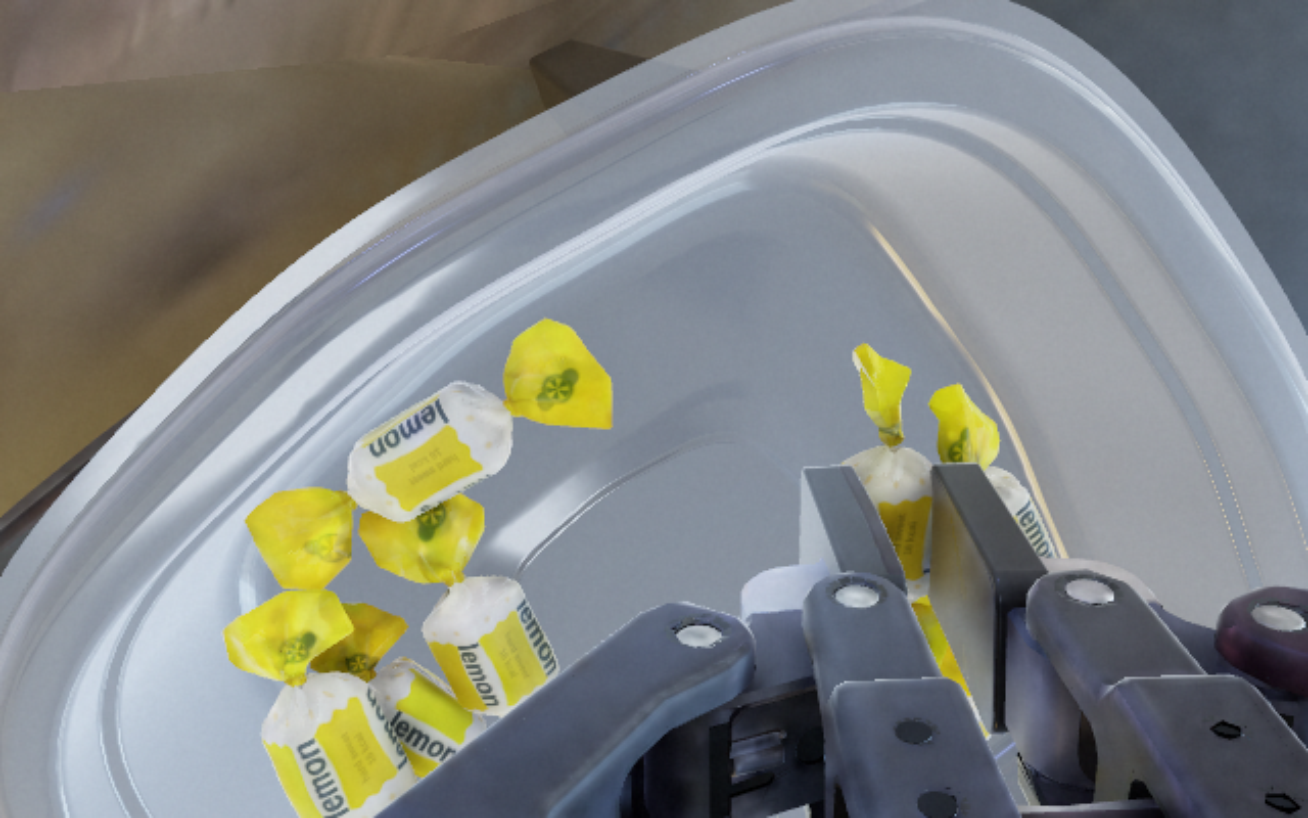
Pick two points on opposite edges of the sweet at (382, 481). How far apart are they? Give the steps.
Actual size: about 5.8 cm
Edges: (259, 550), (597, 362)
Apparent size = sqrt((597 - 259)^2 + (550 - 362)^2) = 387 px
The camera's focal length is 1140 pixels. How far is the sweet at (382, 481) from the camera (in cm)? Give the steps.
Distance from the camera = focal length * actual size / apparent size = 1140 * 5.8 / 387 = 17.1 cm
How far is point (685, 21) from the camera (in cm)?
88.4
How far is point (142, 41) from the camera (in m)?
0.82
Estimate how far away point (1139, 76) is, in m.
0.18
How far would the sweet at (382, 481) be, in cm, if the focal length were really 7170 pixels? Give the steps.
Distance from the camera = focal length * actual size / apparent size = 7170 * 5.8 / 387 = 107.5 cm
